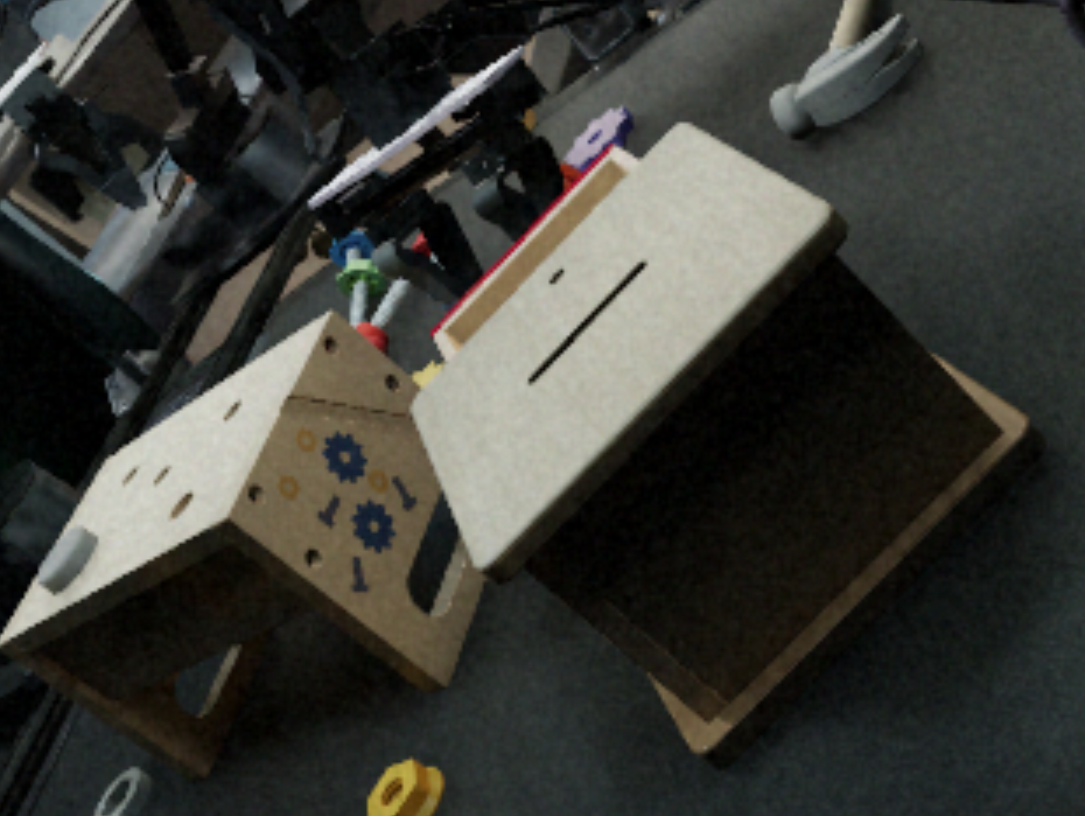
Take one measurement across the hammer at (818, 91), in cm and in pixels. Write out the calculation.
Actual span ≈ 6.6 cm
Endpoints: (781, 129), (881, 28)
Span in the image = √((881 - 781)² + (129 - 28)²) = 142 px
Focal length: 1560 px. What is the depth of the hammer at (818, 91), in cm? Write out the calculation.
Depth = focal length × actual span / span in the image = 1560 × 6.6 / 142 = 72.5 cm
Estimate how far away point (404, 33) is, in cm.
78.1
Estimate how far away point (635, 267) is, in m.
0.528
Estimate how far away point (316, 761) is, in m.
0.727
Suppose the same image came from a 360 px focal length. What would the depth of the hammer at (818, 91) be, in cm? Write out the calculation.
Depth = focal length × actual span / span in the image = 360 × 6.6 / 142 = 16.7 cm
